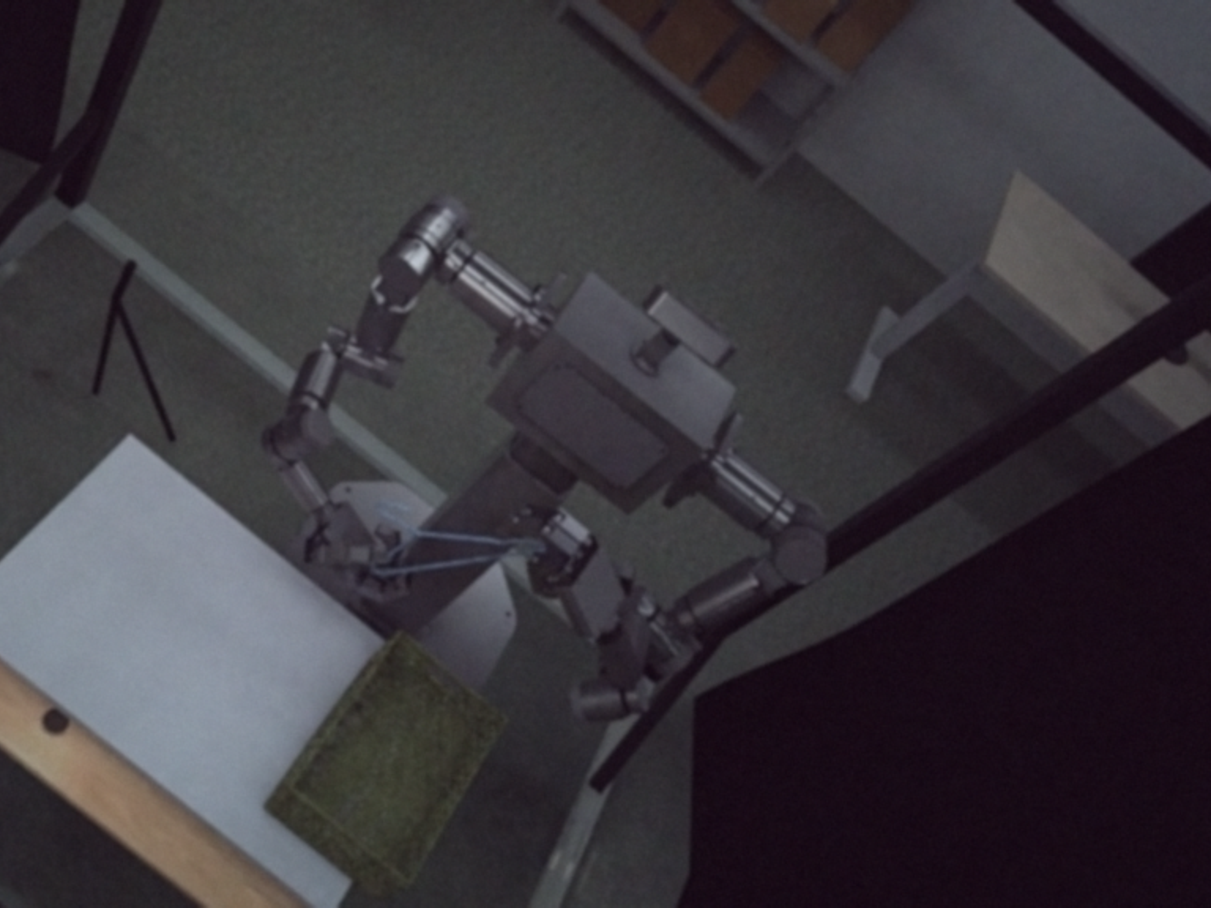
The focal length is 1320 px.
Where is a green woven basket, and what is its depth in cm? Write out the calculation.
Pixel: (426, 825)
Edge pixels: (325, 858), (458, 678)
Span in the image = √((458 − 325)² + (858 − 678)²) = 224 px
Real span ≈ 39.9 cm
Depth = focal length × real span ÷ span in the image = 1320 × 39.9 ÷ 224 = 235.1 cm
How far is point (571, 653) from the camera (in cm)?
351.2
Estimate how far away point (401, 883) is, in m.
2.155
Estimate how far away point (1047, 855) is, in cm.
223.5
